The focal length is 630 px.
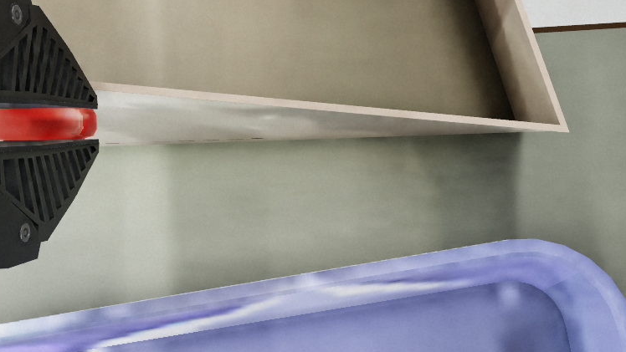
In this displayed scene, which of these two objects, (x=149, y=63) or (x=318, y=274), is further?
(x=149, y=63)

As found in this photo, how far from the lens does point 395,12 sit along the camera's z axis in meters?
0.29

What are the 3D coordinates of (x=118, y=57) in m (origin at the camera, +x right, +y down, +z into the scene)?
(-0.092, -0.056, 0.297)

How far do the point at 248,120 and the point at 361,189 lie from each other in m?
0.07

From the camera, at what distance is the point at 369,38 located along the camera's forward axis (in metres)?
0.29

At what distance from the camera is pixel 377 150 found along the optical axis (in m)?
0.29

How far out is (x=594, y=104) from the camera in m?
0.29

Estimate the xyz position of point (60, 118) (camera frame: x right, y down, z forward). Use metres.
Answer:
(-0.077, -0.018, 0.192)

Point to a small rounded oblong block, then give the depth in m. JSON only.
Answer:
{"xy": [20, 130], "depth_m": 0.191}

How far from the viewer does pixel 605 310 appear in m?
0.26

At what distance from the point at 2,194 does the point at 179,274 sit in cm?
15.1

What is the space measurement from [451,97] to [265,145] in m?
0.09

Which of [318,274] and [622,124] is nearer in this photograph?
[318,274]

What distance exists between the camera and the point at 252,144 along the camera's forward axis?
0.29 meters

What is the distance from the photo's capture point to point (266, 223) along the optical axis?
29.1 centimetres

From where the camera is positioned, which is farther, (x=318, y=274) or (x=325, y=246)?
(x=325, y=246)

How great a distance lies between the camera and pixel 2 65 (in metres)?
0.15

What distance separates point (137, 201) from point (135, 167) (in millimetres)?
16
